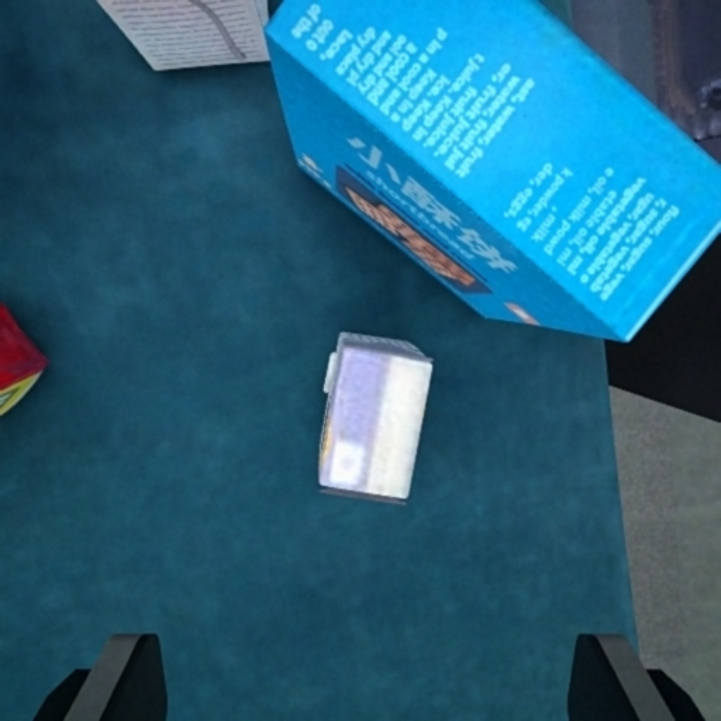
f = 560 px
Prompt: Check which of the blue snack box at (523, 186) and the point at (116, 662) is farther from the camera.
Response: the blue snack box at (523, 186)

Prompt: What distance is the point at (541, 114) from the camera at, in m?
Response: about 0.159 m

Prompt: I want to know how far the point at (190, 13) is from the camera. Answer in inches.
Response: about 9.8 in

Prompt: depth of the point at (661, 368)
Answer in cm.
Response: about 45.2 cm

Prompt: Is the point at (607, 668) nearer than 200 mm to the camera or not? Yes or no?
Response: yes

